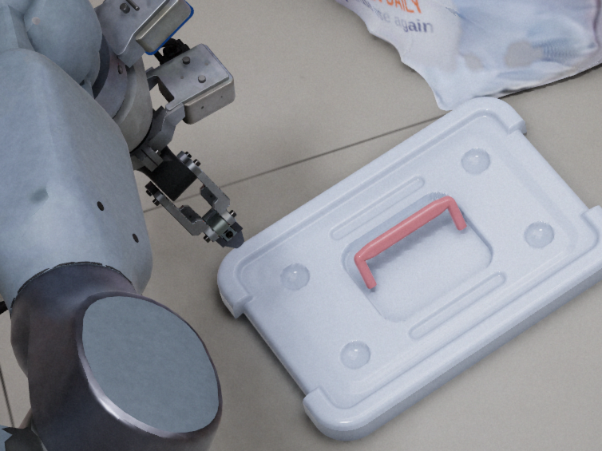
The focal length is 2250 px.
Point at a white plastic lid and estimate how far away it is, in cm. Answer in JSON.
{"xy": [441, 202], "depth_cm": 175.7}
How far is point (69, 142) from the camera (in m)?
1.272
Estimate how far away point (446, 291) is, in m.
1.756
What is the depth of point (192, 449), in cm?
112.0
